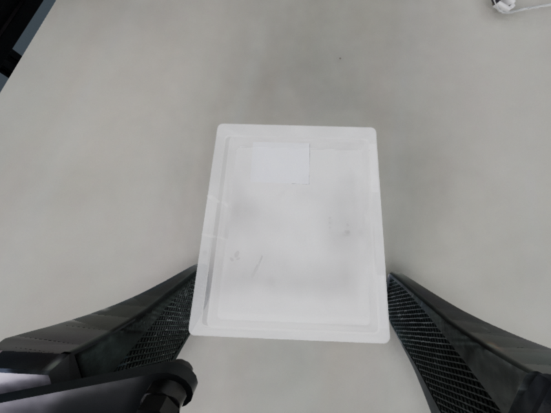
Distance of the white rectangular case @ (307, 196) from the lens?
0.107 m.
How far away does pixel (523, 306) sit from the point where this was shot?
0.106 m.
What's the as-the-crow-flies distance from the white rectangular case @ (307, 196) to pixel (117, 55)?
0.194 m.
